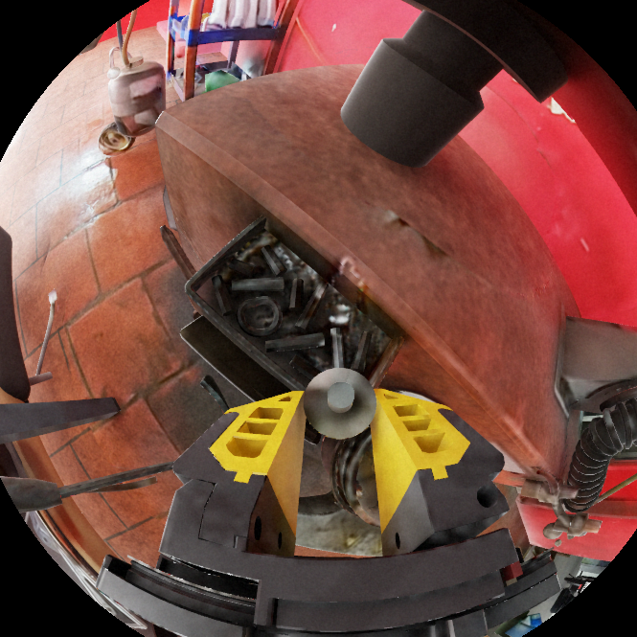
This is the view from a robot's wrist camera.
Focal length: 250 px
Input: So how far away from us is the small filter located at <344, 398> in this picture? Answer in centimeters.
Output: I'd estimate 8.8 centimetres.
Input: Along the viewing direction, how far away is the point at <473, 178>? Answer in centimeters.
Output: Its depth is about 27.3 centimetres.
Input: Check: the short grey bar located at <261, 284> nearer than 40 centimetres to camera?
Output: yes
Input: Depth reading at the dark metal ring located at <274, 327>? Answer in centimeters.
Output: It's 16.7 centimetres away.
